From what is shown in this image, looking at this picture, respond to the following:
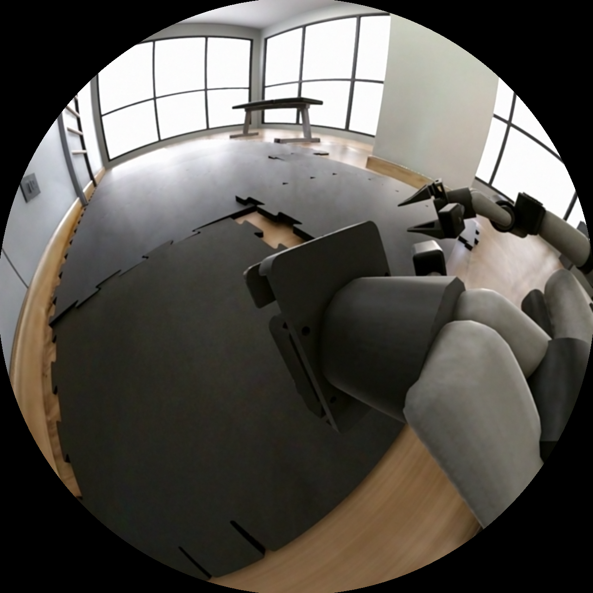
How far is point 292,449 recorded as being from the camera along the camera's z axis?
0.511 ft

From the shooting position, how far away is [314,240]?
7.9 centimetres

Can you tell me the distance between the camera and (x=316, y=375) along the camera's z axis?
0.083 m

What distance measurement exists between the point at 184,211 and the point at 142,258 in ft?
0.631

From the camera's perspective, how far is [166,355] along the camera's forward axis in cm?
20.5

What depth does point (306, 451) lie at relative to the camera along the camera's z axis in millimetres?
155

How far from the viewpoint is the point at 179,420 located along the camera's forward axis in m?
0.159

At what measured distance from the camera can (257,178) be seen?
2.020 feet

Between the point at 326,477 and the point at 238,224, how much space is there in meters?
0.440

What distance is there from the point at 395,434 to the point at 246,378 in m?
0.172

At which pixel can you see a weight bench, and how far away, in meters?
(304,114), 1.324 meters

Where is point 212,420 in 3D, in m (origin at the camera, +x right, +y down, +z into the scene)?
(-0.083, 0.122, 0.166)

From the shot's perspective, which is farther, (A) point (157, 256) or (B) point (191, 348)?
(A) point (157, 256)

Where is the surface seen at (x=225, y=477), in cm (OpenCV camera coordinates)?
(-6.5, 16.7, 12.9)

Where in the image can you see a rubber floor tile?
(162, 222)

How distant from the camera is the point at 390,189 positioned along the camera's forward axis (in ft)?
1.946

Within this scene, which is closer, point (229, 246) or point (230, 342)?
point (230, 342)

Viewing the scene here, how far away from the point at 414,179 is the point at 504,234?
1.967ft

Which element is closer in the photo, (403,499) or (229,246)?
(403,499)
